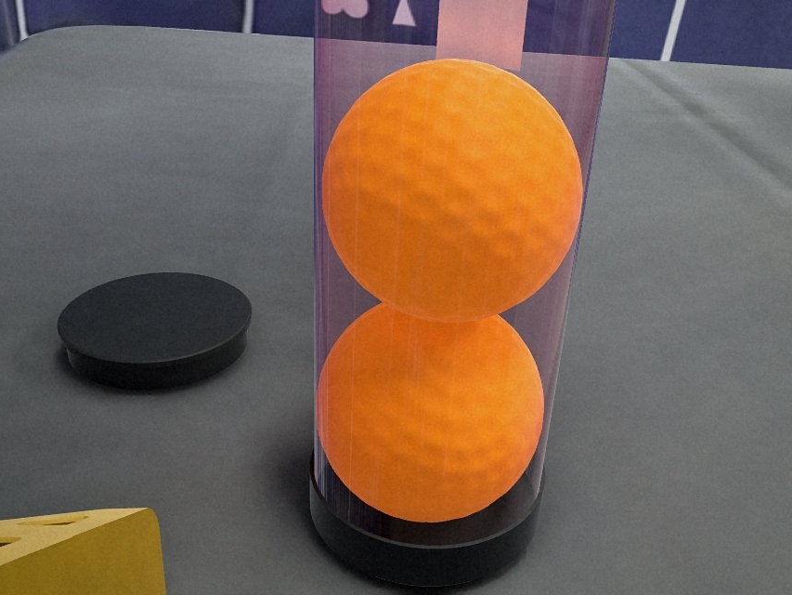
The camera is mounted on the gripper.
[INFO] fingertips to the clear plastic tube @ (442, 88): 0.7 cm to the left, 5.1 cm up, 1.4 cm forward
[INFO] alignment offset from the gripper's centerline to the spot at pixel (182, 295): 7.0 cm to the left, 0.2 cm up
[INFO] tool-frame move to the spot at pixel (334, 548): 2.5 cm to the left, 2.3 cm down, 3.6 cm forward
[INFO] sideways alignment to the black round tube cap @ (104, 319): 8.4 cm to the left
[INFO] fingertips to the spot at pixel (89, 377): 11.6 cm
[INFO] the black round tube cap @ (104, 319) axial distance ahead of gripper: 9.1 cm
